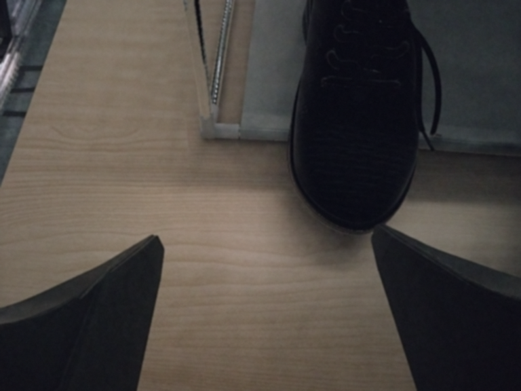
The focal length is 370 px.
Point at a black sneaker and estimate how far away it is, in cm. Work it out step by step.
Pixel: (337, 113)
Endpoints: (291, 117), (440, 117)
Apparent span = 440 - 291 = 149 px
Actual span ≈ 10.5 cm
Depth = focal length · actual span / apparent span = 370 · 10.5 / 149 = 26.1 cm
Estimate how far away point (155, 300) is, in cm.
14.1
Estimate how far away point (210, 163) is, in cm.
31.9
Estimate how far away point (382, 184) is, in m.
0.232
